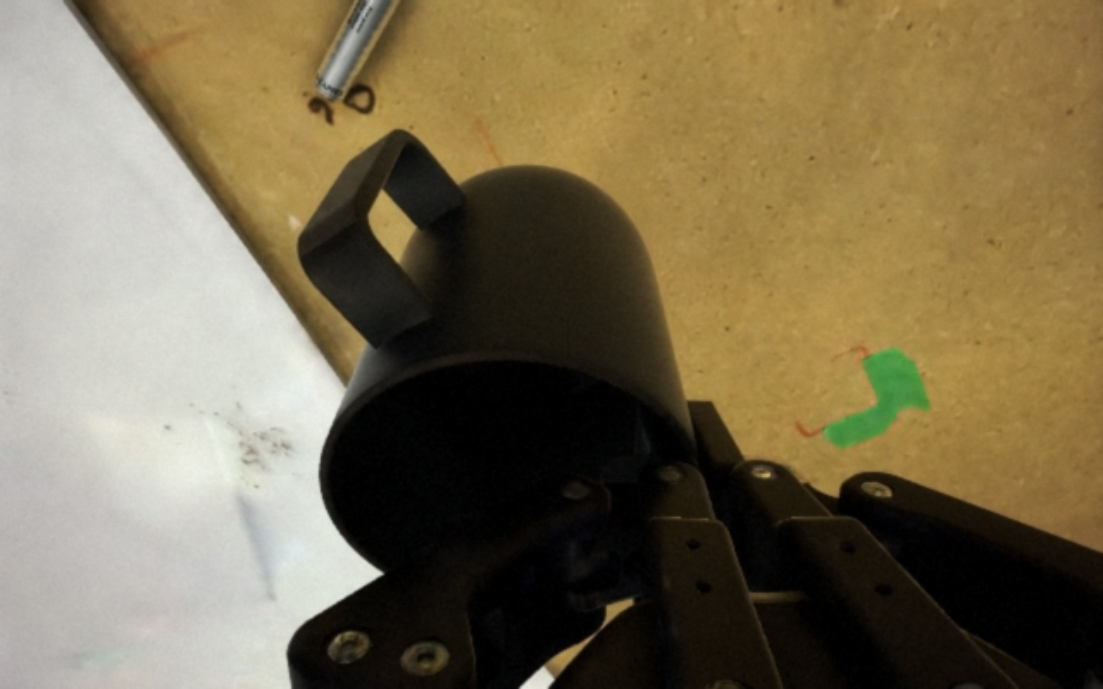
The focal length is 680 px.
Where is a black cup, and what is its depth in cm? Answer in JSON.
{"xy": [536, 378], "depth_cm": 22.0}
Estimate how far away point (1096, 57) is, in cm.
27.9
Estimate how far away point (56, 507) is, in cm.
44.8
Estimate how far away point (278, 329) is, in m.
0.350
